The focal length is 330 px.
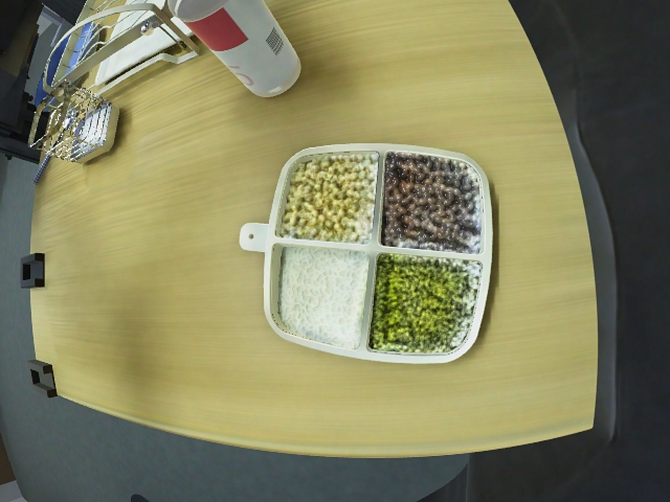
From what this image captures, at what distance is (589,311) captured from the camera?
0.212m

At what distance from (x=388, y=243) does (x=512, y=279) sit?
0.343 feet

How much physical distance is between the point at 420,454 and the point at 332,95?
334 millimetres

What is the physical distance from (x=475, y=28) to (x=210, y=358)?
423 millimetres

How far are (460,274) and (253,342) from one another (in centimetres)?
18.6

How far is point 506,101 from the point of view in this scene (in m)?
0.244

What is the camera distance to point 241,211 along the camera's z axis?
0.978ft

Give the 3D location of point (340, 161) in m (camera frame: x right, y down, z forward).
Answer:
(0.005, -0.073, 0.262)

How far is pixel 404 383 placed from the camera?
24.7cm

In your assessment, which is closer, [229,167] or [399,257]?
[399,257]

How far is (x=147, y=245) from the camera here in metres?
0.328

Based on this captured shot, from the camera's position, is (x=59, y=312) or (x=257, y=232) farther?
(x=59, y=312)

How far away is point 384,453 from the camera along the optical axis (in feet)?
0.802

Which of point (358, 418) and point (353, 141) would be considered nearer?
point (358, 418)

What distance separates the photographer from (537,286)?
22.7 centimetres

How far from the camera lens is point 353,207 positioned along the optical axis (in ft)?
0.828

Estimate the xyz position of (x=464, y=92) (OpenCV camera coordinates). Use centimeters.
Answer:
(11.6, -14.2, 25.5)

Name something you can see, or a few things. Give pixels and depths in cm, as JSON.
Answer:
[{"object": "white divided dish", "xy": [261, 240], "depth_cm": 26.2}, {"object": "white dish rack", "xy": [104, 51], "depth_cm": 29.6}, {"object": "water bottle", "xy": [257, 55], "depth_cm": 23.4}, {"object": "metal utensil basket", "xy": [91, 133], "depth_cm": 36.2}]
